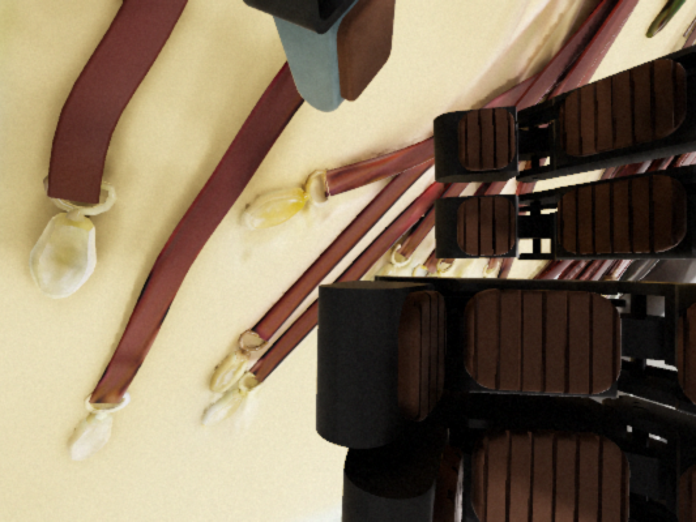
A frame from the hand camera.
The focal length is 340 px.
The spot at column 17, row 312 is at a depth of 15 centimetres.
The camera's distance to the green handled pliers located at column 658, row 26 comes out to 29 centimetres.
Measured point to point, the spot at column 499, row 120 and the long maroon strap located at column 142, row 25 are 13 centimetres apart.
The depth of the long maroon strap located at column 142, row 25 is 12 centimetres.
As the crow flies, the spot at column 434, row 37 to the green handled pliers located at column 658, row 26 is 24 centimetres.
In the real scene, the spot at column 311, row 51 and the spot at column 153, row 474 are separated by 30 centimetres, point to point.
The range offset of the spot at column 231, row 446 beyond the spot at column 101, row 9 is 17 centimetres.
